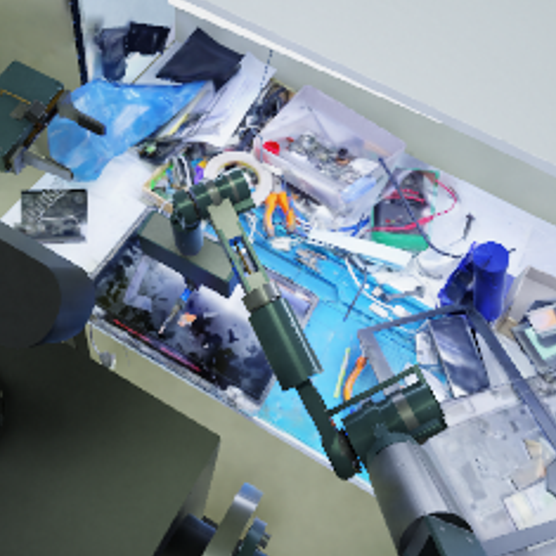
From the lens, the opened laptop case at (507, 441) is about 107 centimeters away.
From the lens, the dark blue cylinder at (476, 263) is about 107 centimeters away.
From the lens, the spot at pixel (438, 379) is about 114 centimeters away.
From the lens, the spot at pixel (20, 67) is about 99 centimeters away.
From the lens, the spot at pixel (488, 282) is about 110 centimeters away.
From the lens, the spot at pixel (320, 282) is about 121 centimeters away.
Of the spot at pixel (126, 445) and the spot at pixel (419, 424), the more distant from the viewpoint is the spot at pixel (419, 424).
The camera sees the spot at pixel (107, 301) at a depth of 113 centimeters.
